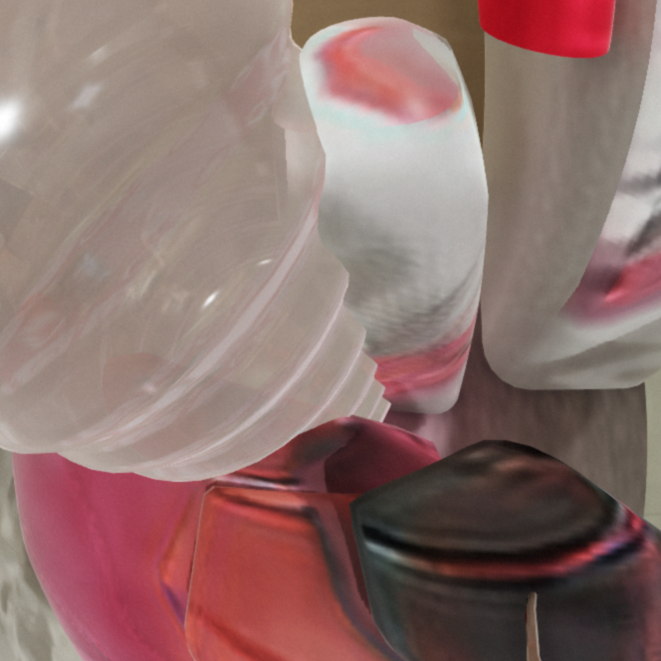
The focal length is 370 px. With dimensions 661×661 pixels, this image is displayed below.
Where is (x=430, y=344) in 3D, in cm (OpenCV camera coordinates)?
(5.7, 0.8, 20.8)

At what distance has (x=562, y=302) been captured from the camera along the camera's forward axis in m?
0.179

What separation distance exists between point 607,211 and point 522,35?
8.5cm

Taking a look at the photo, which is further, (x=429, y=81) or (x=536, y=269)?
(x=536, y=269)

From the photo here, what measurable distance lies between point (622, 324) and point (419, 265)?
136 millimetres

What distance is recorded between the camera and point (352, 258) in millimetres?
152

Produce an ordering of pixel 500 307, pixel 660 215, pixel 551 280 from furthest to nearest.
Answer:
pixel 500 307, pixel 551 280, pixel 660 215

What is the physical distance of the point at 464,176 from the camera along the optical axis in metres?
0.120

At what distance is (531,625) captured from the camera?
7.8cm

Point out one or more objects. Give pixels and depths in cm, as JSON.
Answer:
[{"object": "large translucent bottle", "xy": [142, 224], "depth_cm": 7.2}, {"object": "white bottle", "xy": [429, 190], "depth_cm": 12.1}]

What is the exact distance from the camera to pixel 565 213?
13.9 centimetres

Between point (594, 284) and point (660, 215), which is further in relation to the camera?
point (594, 284)

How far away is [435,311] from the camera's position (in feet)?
0.575

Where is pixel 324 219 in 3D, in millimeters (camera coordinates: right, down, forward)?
(-2, -42, 138)

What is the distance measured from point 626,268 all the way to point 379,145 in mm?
122

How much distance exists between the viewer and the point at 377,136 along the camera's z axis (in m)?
0.111

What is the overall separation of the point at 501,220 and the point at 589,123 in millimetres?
163

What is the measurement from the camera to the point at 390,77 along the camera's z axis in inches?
4.08
